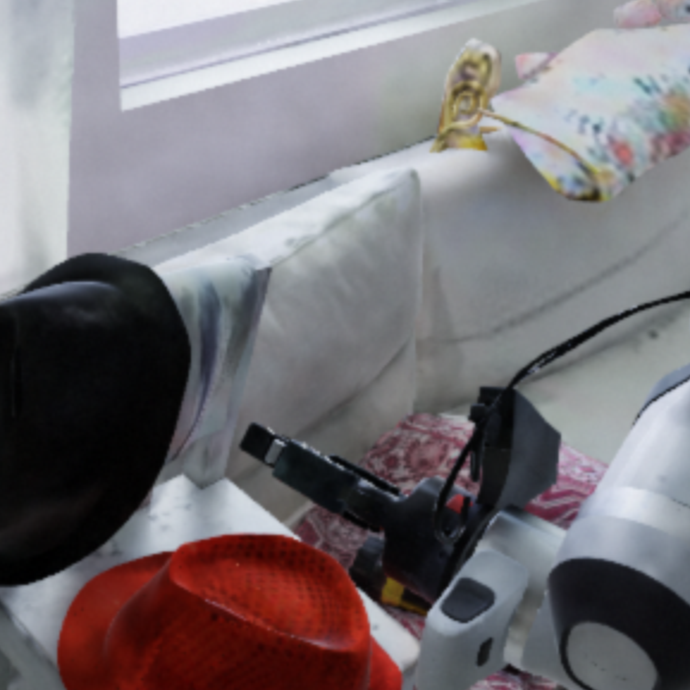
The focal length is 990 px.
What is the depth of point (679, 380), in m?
0.54
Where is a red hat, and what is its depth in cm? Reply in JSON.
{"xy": [151, 660], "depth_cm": 69.9}
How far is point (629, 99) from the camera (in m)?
1.53
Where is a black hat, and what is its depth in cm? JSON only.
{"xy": [20, 495], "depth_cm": 68.1}
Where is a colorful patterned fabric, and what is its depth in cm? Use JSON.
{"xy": [650, 118], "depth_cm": 150.1}
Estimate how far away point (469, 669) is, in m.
0.57
